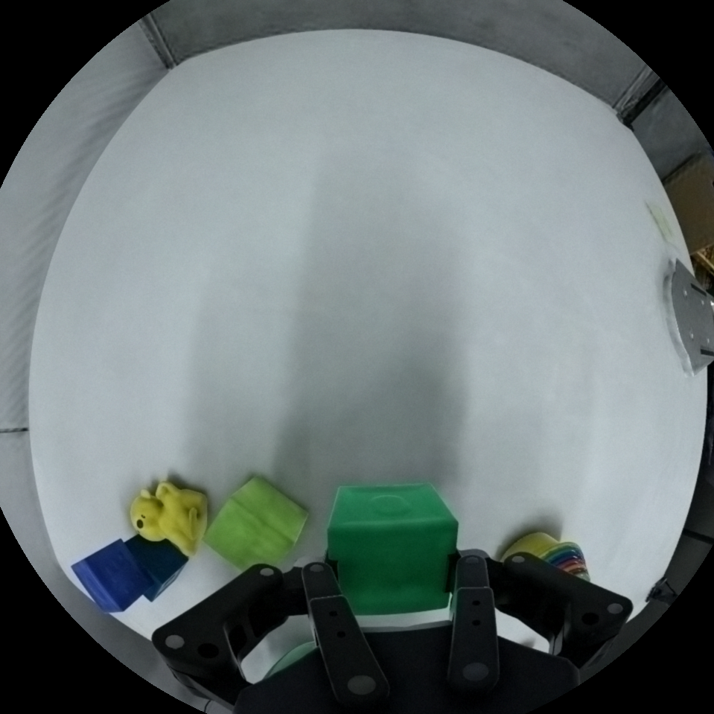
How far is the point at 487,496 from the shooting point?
201mm

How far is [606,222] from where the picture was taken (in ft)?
0.740

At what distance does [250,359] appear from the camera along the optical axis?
0.715 feet

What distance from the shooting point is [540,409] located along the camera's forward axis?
0.680ft

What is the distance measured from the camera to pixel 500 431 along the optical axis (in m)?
0.207

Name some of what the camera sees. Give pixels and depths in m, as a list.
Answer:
- yellow toy animal (150, 517): 0.172 m
- grey plate (675, 323): 0.192 m

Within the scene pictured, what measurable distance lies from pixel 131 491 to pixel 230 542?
0.560ft

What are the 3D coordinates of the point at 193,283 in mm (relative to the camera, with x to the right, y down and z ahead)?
(-159, -70, 227)

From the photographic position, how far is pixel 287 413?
0.698 feet

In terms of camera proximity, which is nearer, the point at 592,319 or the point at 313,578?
the point at 313,578

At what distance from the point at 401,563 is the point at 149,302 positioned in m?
0.306

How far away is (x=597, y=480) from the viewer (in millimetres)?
196

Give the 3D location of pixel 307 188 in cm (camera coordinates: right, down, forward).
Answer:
(-5.1, -16.6, 23.4)

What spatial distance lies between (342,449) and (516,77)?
687 millimetres

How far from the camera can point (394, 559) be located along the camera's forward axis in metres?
0.092

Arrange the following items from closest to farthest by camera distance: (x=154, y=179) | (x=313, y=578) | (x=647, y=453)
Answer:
(x=313, y=578) < (x=647, y=453) < (x=154, y=179)

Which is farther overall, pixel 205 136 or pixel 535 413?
pixel 205 136

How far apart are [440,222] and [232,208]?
0.208 metres
